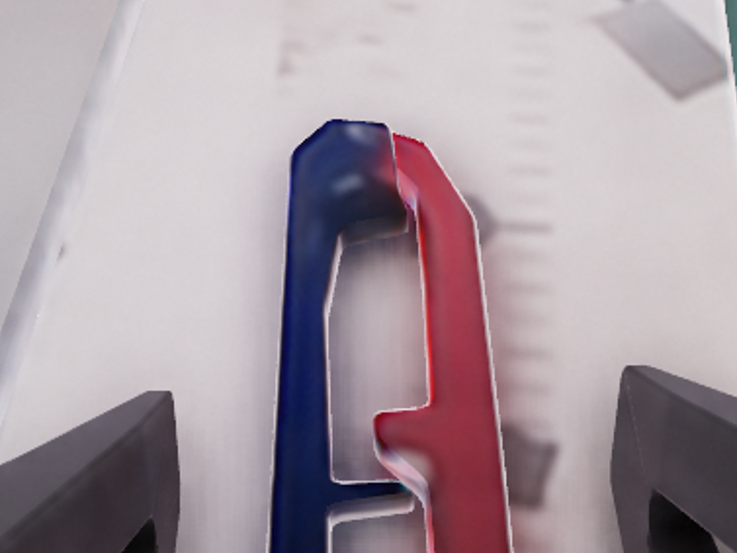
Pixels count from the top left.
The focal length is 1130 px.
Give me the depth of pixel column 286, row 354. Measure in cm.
Roughly 13.4 cm
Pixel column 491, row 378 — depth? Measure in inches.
Roughly 5.2 in
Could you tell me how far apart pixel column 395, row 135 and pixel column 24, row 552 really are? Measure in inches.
Roughly 3.8 in
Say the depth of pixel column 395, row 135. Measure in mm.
Roughly 155 mm
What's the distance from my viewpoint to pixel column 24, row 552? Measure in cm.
Roughly 7.0 cm
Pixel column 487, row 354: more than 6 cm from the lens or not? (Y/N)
Y
